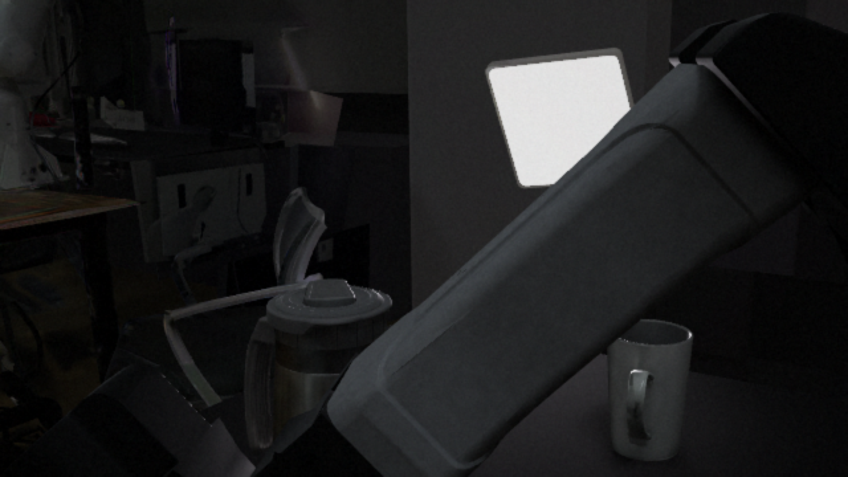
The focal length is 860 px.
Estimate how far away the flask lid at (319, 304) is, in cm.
61.1
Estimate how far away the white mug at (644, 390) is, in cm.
88.4
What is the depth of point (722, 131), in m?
0.275
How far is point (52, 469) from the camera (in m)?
0.338
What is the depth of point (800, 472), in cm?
83.6
